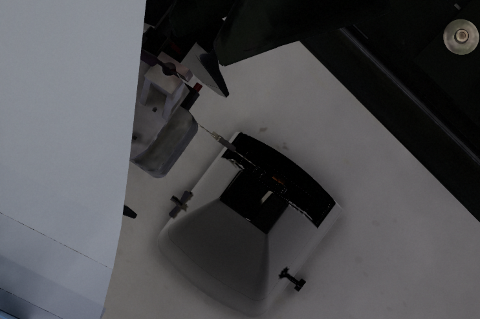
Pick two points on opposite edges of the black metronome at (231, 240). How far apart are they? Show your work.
Actual size ≈ 11.3 cm
Edges: (204, 293), (278, 151)
Size in pixels = √((278 - 204)² + (293 - 151)²) = 160 px
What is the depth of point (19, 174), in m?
1.185
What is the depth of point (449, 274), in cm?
178.4
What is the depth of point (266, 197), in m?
1.582
